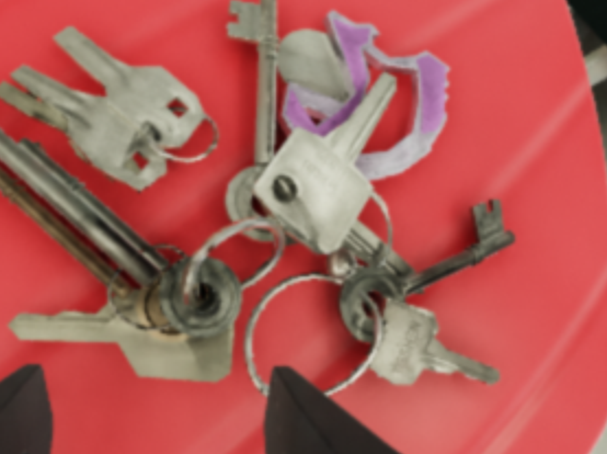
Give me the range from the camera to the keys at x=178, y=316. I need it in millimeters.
106 millimeters.

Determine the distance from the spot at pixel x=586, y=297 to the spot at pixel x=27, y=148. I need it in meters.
0.187 meters.

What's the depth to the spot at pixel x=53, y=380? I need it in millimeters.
103 millimeters.

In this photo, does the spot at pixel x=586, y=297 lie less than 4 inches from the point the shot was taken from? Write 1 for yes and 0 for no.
0

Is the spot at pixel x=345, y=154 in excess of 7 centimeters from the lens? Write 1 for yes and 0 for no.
1

